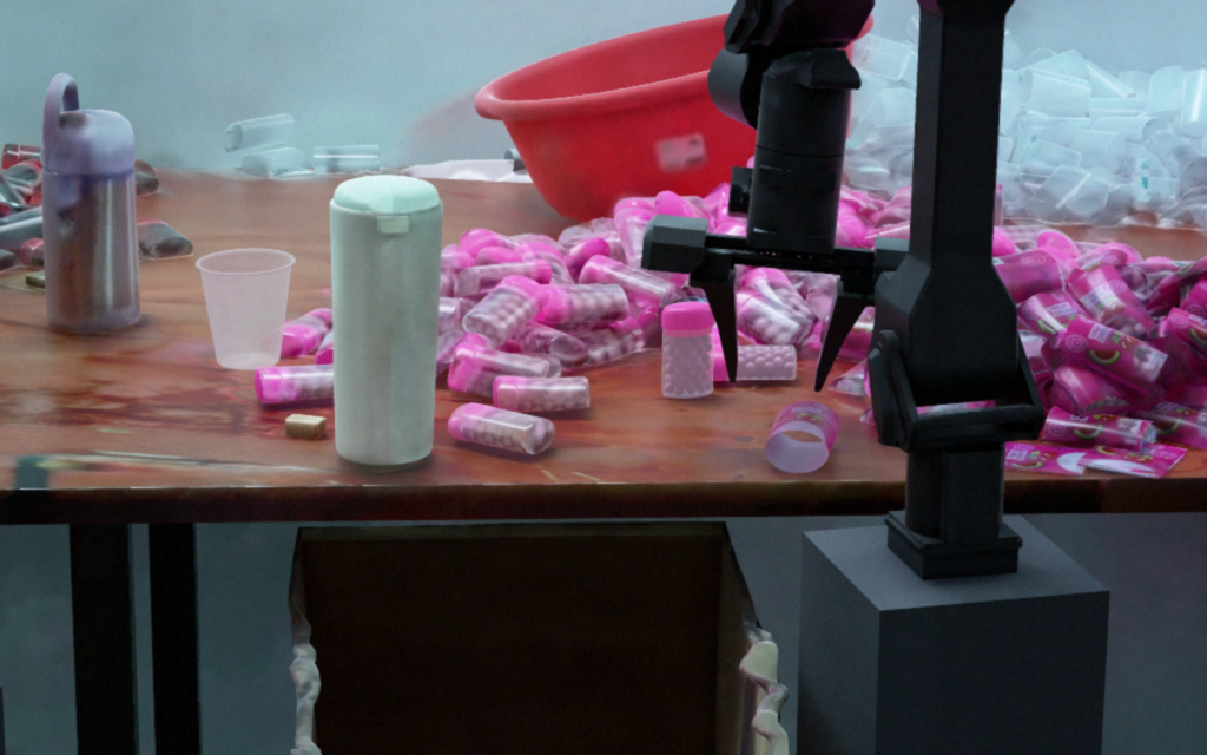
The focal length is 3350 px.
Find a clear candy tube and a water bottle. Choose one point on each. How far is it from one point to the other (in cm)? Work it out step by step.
Clear candy tube: pixel (688, 349), depth ≈ 226.9 cm
Water bottle: pixel (78, 261), depth ≈ 241.0 cm
Difference in the image plane ≈ 44.0 cm
Depth difference = 241.0 - 226.9 = 14.1 cm
Distance = √(difference in the image plane² + depth difference²) = √(44.0² + 14.1²) = 46.2 cm
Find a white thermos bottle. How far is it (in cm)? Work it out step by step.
Pixel: (401, 228)
Edges: (386, 176), (386, 464)
Size in the image = 464 - 176 = 288 px
Real size ≈ 18.2 cm
Distance = focal length · real size / size in the image = 3350 · 18.2 / 288 = 211.7 cm
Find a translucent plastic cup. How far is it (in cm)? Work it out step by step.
Pixel: (259, 289)
Edges: (207, 309), (286, 309)
Size in the image = 286 - 207 = 79 px
Real size ≈ 5.5 cm
Distance = focal length · real size / size in the image = 3350 · 5.5 / 79 = 233.2 cm
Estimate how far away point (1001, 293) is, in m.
1.934
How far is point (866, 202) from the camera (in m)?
2.545
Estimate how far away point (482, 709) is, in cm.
232.3
